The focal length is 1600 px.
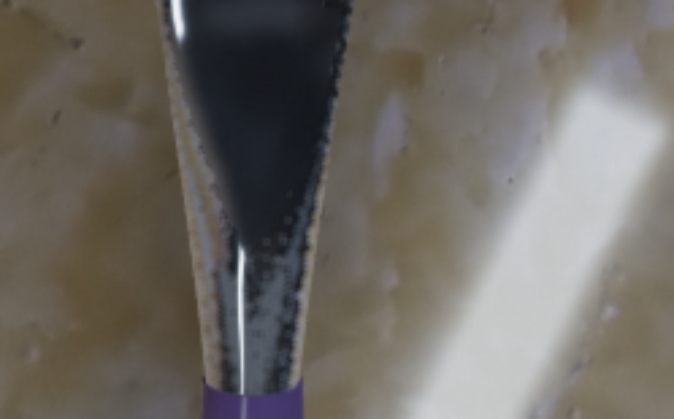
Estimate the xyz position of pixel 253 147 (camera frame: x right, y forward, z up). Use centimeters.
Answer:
(-0.9, 17.3, 0.7)

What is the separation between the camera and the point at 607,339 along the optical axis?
0.409m

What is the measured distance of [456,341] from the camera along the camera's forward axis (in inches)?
16.04

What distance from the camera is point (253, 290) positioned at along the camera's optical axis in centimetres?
17.5

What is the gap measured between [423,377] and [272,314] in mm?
233

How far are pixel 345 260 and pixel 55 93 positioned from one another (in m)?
0.089

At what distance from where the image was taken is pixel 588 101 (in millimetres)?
429

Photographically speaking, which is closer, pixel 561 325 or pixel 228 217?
pixel 228 217

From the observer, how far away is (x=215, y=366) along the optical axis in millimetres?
178

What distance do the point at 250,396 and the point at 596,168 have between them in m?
0.260

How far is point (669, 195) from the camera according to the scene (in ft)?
1.385

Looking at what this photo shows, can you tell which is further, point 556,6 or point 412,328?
point 556,6

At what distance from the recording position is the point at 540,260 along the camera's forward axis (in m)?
0.415

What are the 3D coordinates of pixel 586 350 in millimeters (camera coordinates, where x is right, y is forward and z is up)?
(63, 408, -36)

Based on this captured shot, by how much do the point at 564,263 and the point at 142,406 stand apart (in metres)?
0.114

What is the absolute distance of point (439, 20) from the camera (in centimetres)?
43.5

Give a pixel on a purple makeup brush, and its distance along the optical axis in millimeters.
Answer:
(215, 14), 172 millimeters
